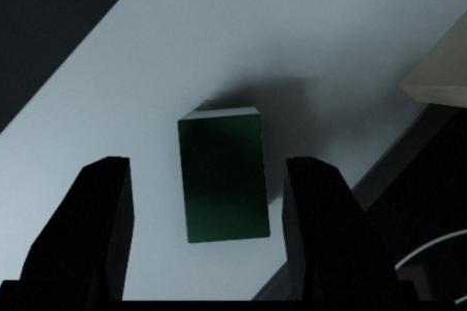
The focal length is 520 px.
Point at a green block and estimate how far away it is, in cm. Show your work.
Location: (215, 192)
Opposite edges: (218, 110), (229, 240)
Size in the image = √((229 − 218)² + (240 − 110)²) = 130 px
Physical size ≈ 4.0 cm
Distance = focal length × physical size / size in the image = 520 × 4.0 / 130 = 16.0 cm
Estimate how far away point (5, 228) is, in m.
0.200
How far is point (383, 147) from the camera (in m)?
0.196
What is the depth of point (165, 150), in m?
0.198
